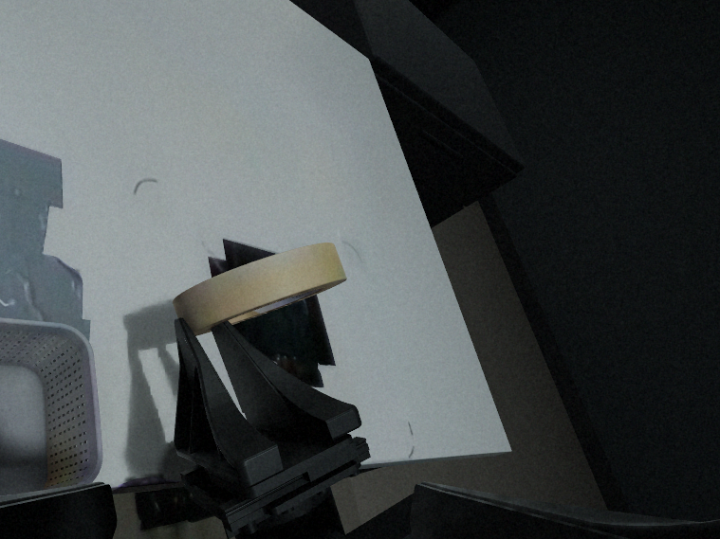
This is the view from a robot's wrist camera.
The beige tape at (303,264) sits 19.9 centimetres from the gripper's fingertips.
Moving straight along its axis, the tool tip reaches the level of the spot at pixel (127,368) after 24.5 centimetres.
